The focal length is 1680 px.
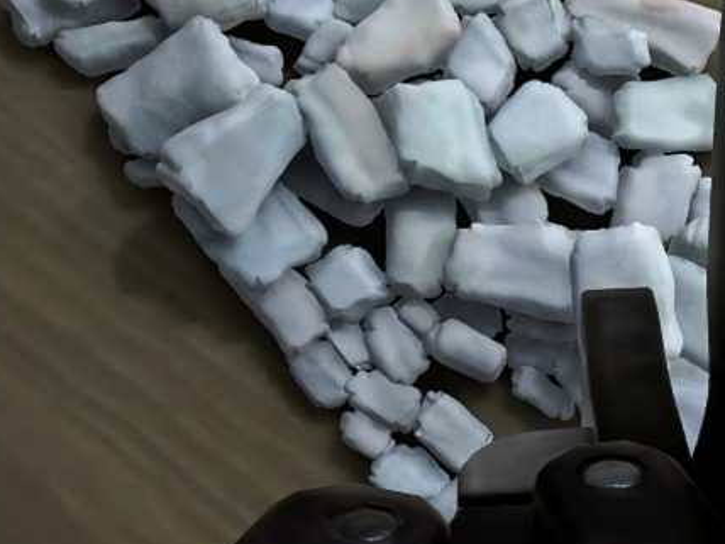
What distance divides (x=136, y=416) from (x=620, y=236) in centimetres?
11.2

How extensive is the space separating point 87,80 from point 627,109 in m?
0.116

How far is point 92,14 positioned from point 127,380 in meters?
0.078

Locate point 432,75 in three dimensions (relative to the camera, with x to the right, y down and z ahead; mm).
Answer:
(15, -42, 363)

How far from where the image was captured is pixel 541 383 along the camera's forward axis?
0.356 metres

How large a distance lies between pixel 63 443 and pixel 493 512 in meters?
0.250

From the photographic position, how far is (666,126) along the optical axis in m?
0.348

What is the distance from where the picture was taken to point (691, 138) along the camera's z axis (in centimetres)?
35.0

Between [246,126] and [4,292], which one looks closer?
[246,126]

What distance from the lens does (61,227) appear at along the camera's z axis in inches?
14.53

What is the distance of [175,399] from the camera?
36.7cm

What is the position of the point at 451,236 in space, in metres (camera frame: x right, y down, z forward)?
(0.019, -0.007, 0.352)

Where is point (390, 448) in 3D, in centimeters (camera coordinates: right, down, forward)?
(0.6, 3.8, 35.9)

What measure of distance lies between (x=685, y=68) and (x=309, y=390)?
0.343 feet

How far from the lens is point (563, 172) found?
0.352m

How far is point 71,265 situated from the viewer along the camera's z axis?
0.369 meters

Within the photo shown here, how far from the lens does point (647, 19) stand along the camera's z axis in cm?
34.9

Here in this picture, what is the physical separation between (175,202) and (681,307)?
4.23 inches

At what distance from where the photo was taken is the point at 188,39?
0.349 meters
